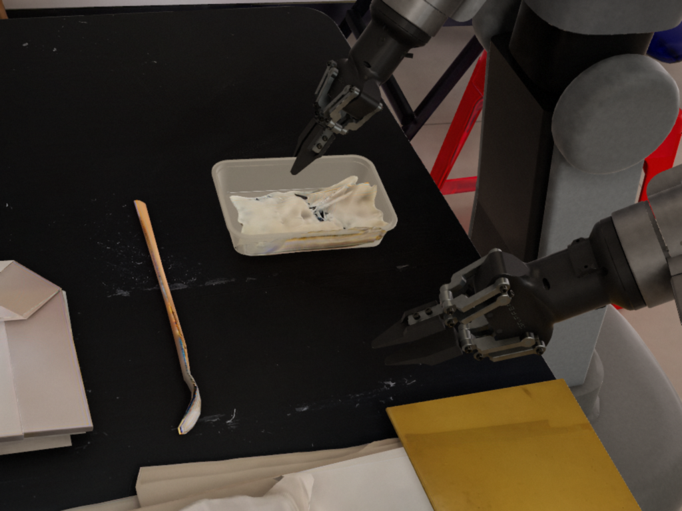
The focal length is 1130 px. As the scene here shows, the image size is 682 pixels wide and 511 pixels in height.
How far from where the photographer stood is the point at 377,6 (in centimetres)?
111.7

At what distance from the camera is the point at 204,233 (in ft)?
3.744

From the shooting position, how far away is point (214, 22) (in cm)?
143.2

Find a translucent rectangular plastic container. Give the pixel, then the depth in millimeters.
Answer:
(363, 211), 1164 millimeters

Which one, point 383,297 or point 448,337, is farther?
point 383,297

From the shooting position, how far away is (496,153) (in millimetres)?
1430

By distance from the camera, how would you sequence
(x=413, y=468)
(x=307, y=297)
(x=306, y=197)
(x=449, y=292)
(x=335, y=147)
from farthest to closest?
(x=335, y=147), (x=306, y=197), (x=307, y=297), (x=413, y=468), (x=449, y=292)

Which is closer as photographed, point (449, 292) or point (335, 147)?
point (449, 292)

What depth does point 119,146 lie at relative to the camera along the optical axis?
121.9 cm

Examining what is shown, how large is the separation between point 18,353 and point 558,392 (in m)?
0.480

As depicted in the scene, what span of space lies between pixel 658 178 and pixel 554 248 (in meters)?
0.557

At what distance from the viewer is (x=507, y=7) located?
4.391 ft

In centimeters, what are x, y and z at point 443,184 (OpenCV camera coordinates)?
(21.2, -14.7, 234.4)

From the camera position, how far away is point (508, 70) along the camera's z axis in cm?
132.4

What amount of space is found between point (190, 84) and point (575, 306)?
2.176ft

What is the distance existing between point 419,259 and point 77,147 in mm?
385

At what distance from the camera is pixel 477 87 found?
2.094 metres

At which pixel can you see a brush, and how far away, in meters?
(182,356), 1.002 meters

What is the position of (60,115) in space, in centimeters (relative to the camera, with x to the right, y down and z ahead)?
(-30.9, -15.4, 124.2)
